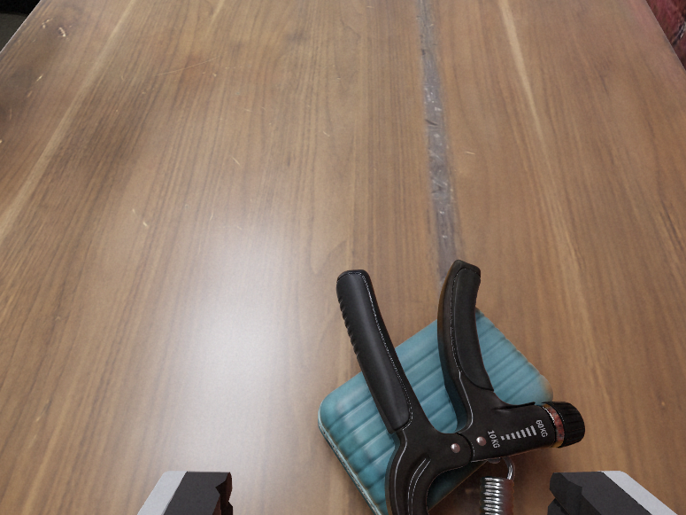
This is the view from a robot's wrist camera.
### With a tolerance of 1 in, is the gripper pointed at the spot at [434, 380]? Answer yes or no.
No

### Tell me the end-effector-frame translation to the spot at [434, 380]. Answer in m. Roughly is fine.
0.05 to the right, 0.02 down, 0.12 forward

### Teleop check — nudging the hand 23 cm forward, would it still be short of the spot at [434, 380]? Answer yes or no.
No

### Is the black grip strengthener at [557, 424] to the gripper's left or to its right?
right

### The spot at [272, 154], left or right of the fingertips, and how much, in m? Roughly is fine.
0.06 to the left

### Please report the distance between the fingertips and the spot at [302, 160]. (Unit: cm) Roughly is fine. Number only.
32

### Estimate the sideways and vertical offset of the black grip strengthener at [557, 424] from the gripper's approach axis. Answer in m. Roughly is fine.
0.10 to the right, 0.03 down

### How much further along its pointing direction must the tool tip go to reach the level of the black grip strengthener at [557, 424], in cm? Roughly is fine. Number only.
9

